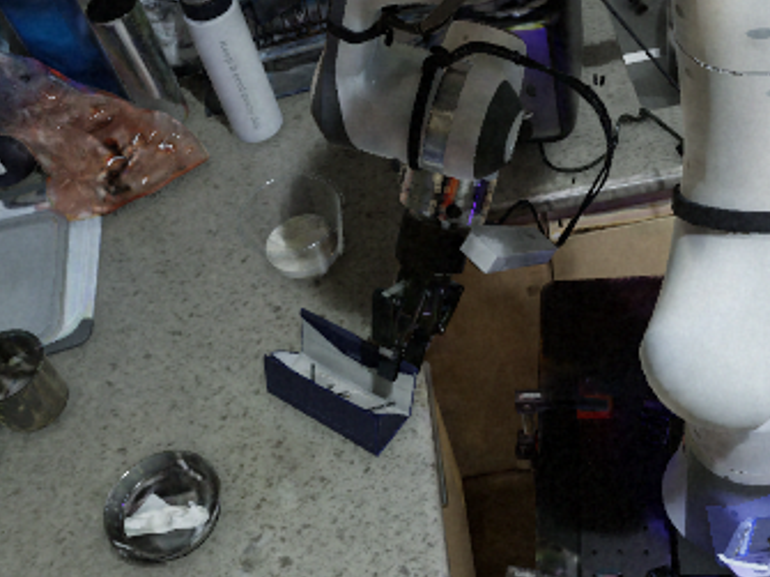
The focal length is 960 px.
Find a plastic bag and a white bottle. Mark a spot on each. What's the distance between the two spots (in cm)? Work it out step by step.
Plastic bag: pixel (116, 157), depth ≈ 128.3 cm
White bottle: pixel (251, 93), depth ≈ 127.6 cm
Offset in the image plane ≈ 20.2 cm
Depth offset = 128.3 - 127.6 = 0.7 cm
Straight-line distance = √(offset in the image plane² + depth offset²) = √(20.2² + 0.7²) = 20.2 cm
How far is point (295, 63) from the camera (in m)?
1.409
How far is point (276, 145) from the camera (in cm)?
133.5
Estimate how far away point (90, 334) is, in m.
1.207
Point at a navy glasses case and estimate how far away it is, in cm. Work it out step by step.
Position in the image: (325, 336)
Edge pixels: (316, 420), (364, 340)
Span in the image = √((364 - 316)² + (420 - 340)²) = 93 px
Real span ≈ 10.6 cm
Distance = focal length · real span / span in the image = 960 · 10.6 / 93 = 109.4 cm
